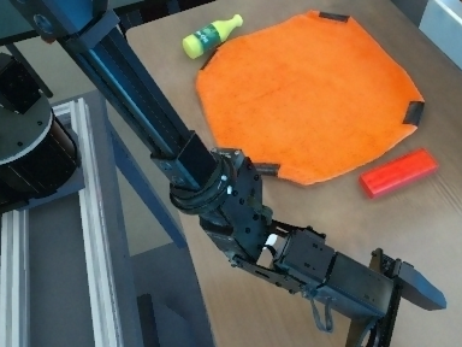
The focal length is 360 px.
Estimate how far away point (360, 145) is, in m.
0.455
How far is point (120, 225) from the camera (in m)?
0.427
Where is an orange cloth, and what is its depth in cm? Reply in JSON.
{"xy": [330, 123], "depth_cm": 47.9}
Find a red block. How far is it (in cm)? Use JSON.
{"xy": [400, 168], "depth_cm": 41.8}
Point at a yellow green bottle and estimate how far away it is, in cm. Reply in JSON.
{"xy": [206, 39], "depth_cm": 55.7}
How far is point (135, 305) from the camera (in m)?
0.385
